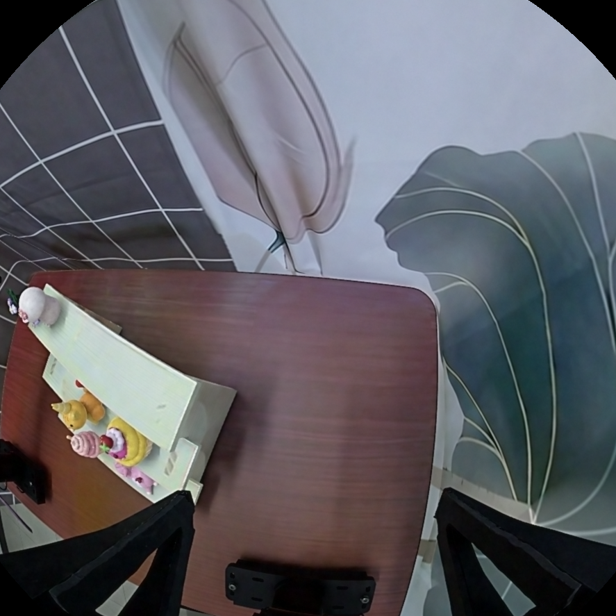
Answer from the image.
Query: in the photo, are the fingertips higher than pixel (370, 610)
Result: Yes.
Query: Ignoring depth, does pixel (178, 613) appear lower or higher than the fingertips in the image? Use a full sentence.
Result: In the image, pixel (178, 613) appears lower than the fingertips.
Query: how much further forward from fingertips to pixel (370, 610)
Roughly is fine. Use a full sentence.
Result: Measured along the approach axis, the fingertips are short of pixel (370, 610) by 8 cm.
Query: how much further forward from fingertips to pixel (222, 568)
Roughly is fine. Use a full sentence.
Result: Measured along the approach axis, the fingertips are short of pixel (222, 568) by 13 cm.
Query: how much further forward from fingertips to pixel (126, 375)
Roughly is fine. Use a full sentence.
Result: Measured along the approach axis, the fingertips are short of pixel (126, 375) by 12 cm.
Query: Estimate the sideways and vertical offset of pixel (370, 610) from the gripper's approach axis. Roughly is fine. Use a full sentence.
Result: In the end effector's frame, pointing the fingers straight at pixel (370, 610) calls for a shift of 9 cm right and 41 cm down.
